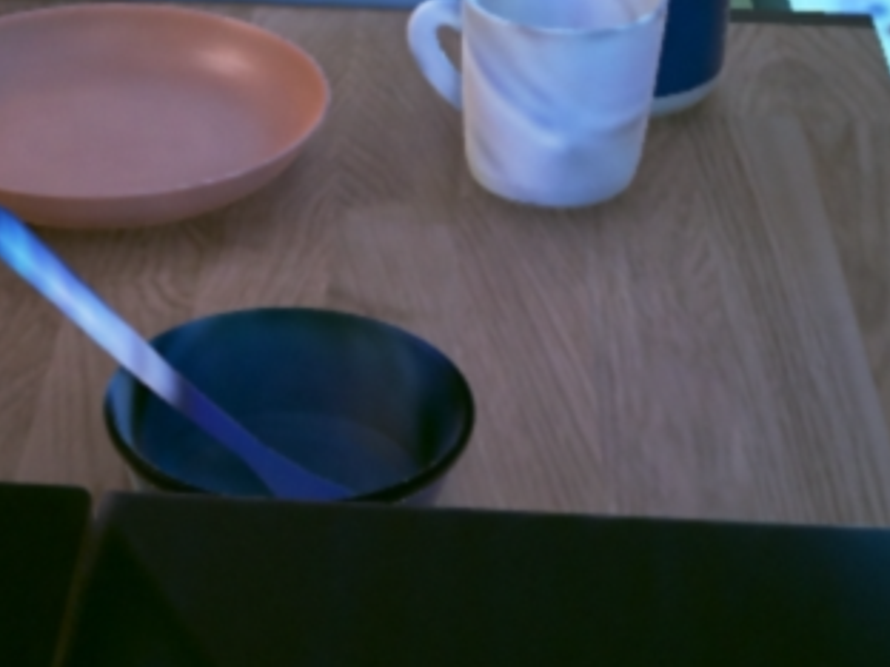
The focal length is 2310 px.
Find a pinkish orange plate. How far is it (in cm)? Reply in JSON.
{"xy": [106, 104], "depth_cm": 104.1}
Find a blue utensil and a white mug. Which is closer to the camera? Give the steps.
Blue utensil: pixel (115, 337), depth ≈ 77.1 cm
White mug: pixel (577, 24), depth ≈ 98.4 cm
Comparison: 77.1 < 98.4
Closer: blue utensil
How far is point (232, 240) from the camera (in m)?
0.939
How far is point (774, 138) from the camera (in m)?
1.011
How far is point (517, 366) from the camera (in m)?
0.852
